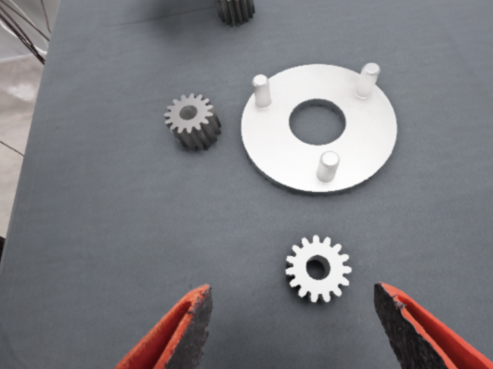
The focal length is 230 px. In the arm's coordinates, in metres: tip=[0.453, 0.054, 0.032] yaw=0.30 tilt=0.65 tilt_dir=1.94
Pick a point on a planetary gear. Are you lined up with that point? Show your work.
Planetary gear: at (309, 285)
Where the gripper would land, going straight down: (292, 297)
Error right in the picture ≈ 0.011 m
Error up in the picture ≈ 0.008 m
Picture right, in the arm's axes = (cos(yaw), sin(yaw)) = (cos(0.30), sin(0.30)) = (0.955, 0.296)
Picture up, in the arm's axes = (-sin(yaw), cos(yaw)) = (-0.296, 0.955)
Move = error right * picture right + error up * picture up = 0.011 * (0.955, 0.296) + 0.008 * (-0.296, 0.955) = (0.008, 0.011) m
Target = tip + move = (0.453, 0.054) + (0.008, 0.011) = (0.461, 0.065) m
Length of the move = sqrt(0.008^2 + 0.011^2) = 0.014 m
Lined up (within 0.02 m)? 0.014 < 0.02, so yes
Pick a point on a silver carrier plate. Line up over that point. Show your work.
Silver carrier plate: at (265, 127)
Where the gripper would land, going straight down: (292, 297)
Error right in the picture ≈ -0.019 m
Error up in the picture ≈ 0.143 m
Picture right, in the arm's axes = (cos(yaw), sin(yaw)) = (cos(0.30), sin(0.30)) = (0.955, 0.296)
Picture up, in the arm's axes = (-sin(yaw), cos(yaw)) = (-0.296, 0.955)
Move = error right * picture right + error up * picture up = -0.019 * (0.955, 0.296) + 0.143 * (-0.296, 0.955) = (-0.060, 0.131) m
Target = tip + move = (0.453, 0.054) + (-0.060, 0.131) = (0.393, 0.185) m
Length of the move = sqrt((-0.060)^2 + 0.131^2) = 0.144 m
Lined up already (within 0.02 m)? 0.144 >= 0.02, so no
